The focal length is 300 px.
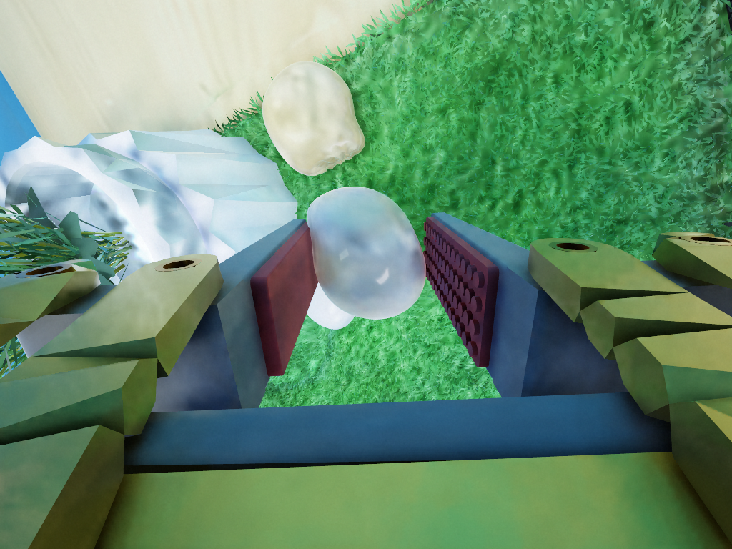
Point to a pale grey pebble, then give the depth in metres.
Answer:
(355, 277), 0.095 metres

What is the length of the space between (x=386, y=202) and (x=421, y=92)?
0.201 feet

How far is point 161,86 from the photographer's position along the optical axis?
159mm

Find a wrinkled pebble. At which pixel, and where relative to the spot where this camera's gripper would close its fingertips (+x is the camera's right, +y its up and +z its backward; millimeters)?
(297,93), offset (-27, 59, -5)

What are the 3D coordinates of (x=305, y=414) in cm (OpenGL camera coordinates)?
(-0.5, -1.1, -2.3)

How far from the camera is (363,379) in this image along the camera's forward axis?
187 millimetres

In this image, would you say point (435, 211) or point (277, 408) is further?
point (435, 211)

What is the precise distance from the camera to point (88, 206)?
0.428ft

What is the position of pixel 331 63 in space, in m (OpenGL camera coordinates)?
(-0.015, 0.092, -0.132)

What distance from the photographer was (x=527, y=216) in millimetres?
127

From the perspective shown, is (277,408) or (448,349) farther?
(448,349)

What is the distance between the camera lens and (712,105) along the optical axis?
10.1 cm

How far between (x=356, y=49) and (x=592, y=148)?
0.327 ft

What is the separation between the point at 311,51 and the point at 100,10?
0.385ft

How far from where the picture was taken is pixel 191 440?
0.021 meters

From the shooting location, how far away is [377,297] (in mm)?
99

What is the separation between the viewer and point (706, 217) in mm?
113

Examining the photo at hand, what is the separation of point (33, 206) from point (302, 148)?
9.7cm
